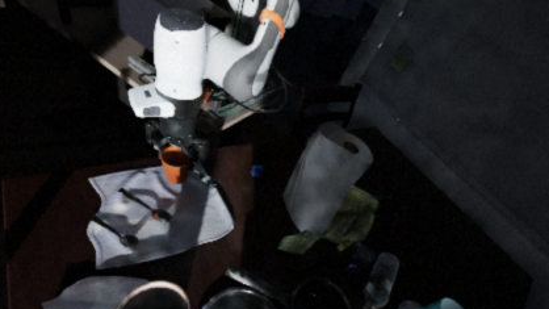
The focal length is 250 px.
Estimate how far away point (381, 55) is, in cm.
136.8
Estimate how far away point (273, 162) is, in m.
0.93
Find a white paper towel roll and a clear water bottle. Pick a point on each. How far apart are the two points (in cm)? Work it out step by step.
White paper towel roll: pixel (318, 186), depth ≈ 64.2 cm
Clear water bottle: pixel (376, 292), depth ≈ 65.2 cm
Gap in the image plane ≈ 32.0 cm
Depth gap = 65.2 - 64.2 = 1.0 cm
Total distance = sqrt(gap in the image plane^2 + depth gap^2) = sqrt(32.0^2 + 1.0^2) = 32.0 cm
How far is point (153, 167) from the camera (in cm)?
71.6
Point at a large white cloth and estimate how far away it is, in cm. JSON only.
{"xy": [205, 208], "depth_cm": 69.3}
